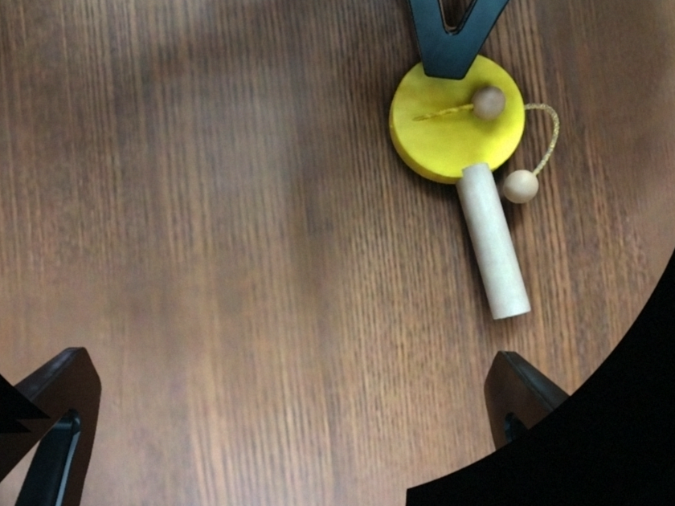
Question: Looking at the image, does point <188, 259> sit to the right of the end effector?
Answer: no

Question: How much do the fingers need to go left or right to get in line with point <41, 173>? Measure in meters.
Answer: 0.099 m to the left

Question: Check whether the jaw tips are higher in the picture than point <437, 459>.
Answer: yes

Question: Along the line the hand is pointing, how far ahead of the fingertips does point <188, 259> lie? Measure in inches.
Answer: about 2.9 in

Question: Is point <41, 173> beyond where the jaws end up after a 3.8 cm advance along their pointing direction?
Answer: yes

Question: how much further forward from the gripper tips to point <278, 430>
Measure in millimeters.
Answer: about 31 mm

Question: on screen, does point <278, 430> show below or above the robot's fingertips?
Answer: below

